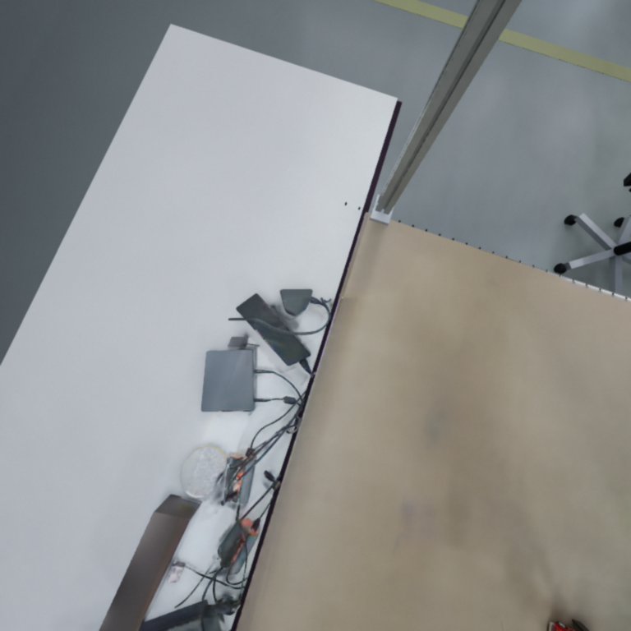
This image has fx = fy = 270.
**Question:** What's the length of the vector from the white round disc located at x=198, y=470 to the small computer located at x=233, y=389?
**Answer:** 8 inches

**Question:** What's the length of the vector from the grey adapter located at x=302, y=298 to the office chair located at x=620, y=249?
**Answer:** 74 inches

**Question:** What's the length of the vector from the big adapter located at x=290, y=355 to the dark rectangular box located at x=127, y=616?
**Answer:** 24 inches

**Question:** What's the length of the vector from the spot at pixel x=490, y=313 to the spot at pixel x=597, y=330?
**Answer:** 12 inches

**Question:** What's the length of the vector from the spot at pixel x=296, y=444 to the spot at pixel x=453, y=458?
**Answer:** 16 inches

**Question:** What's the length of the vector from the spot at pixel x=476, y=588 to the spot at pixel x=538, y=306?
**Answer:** 28 inches

